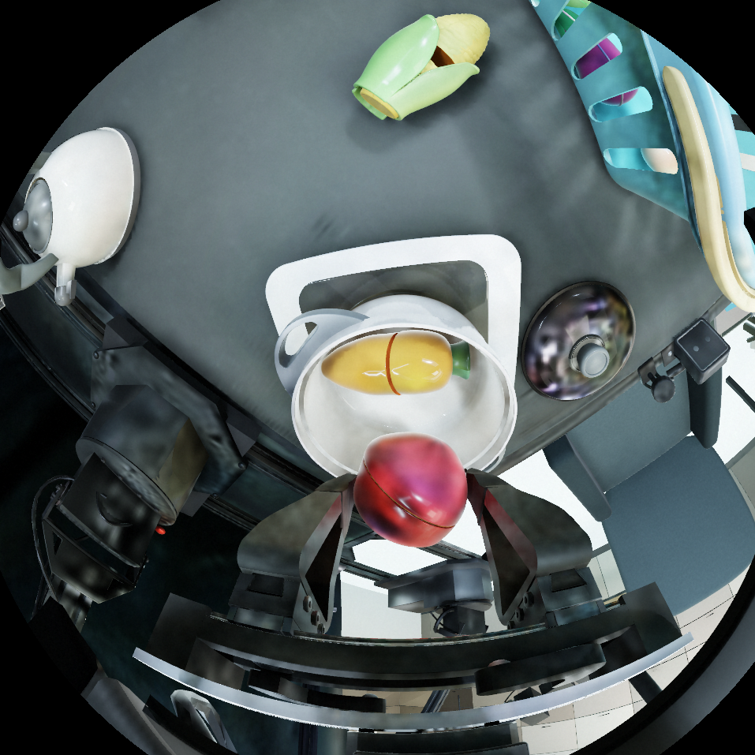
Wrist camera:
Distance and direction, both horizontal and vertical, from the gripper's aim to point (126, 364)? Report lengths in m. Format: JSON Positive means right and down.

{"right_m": -0.252, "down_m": -0.042}

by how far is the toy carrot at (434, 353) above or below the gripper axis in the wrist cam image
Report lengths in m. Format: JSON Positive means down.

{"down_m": -0.053}

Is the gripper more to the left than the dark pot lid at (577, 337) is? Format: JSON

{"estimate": true}

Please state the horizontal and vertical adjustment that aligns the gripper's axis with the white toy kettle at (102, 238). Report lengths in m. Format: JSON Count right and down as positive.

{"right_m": -0.230, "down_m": -0.153}

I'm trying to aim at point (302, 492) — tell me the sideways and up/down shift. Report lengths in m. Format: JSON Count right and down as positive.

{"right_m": -0.118, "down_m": 0.138}

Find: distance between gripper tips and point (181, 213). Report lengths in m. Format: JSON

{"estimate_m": 0.242}

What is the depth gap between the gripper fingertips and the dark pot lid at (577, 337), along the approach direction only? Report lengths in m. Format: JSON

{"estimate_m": 0.088}

